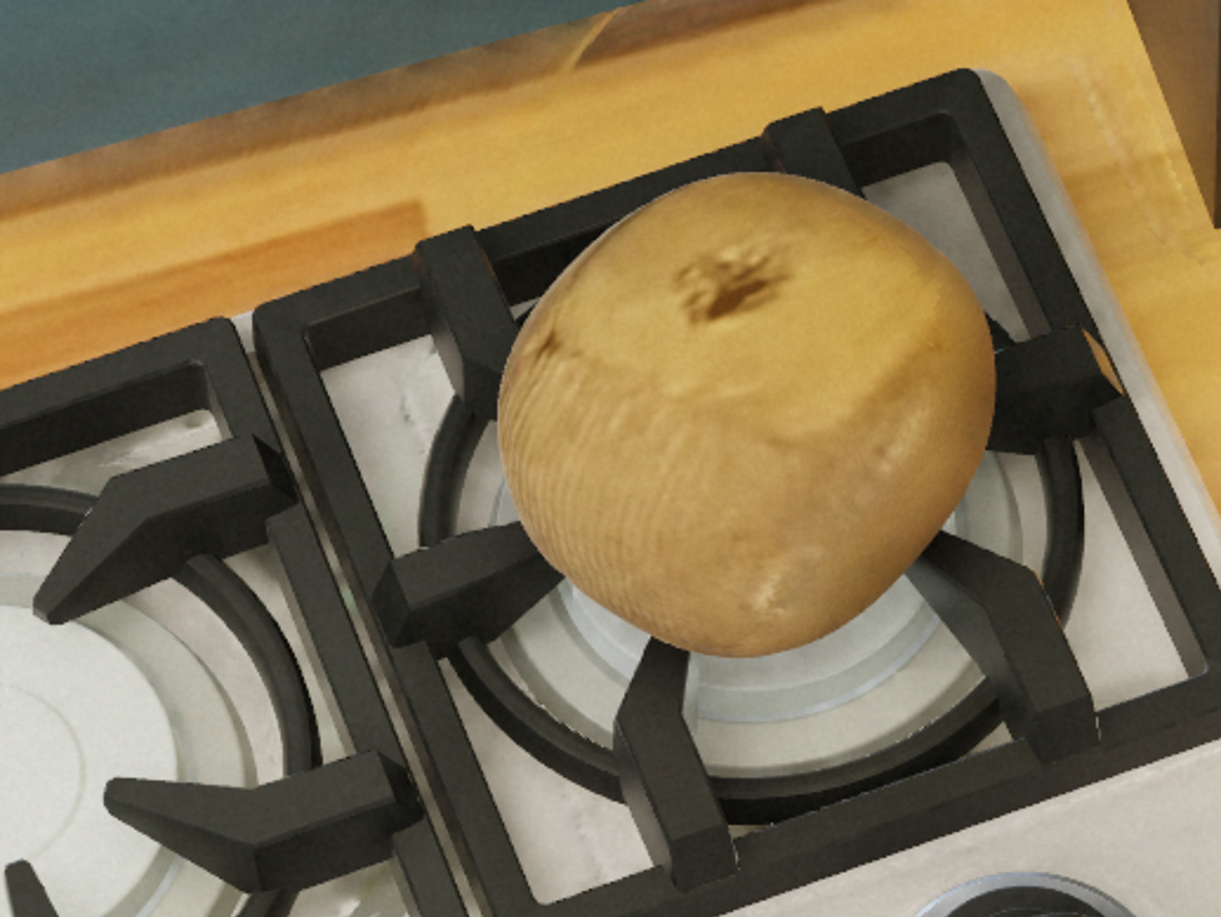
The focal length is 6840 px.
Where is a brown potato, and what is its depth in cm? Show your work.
Pixel: (828, 380)
Opposite edges: (584, 595), (904, 222)
Size in pixels = √((904 − 584)² + (595 − 222)²) = 491 px
Actual size ≈ 8.3 cm
Depth = focal length × actual size ÷ size in pixels = 6840 × 8.3 ÷ 491 = 115.6 cm
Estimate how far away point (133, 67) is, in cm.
117.9
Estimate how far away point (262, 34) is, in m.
1.182
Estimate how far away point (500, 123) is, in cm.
125.9
